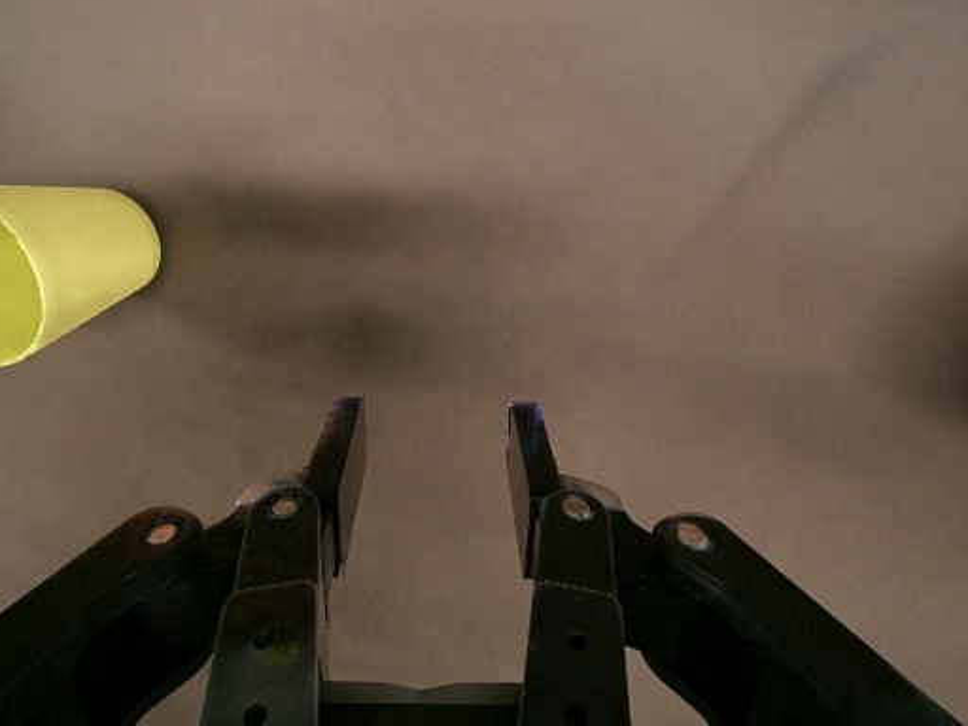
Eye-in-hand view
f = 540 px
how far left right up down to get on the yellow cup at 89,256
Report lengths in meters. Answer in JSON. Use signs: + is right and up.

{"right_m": -0.157, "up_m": 0.022}

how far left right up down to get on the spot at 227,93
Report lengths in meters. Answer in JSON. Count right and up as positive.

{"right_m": -0.106, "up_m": 0.090}

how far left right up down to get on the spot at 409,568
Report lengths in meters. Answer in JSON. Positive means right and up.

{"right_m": -0.025, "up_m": -0.186}

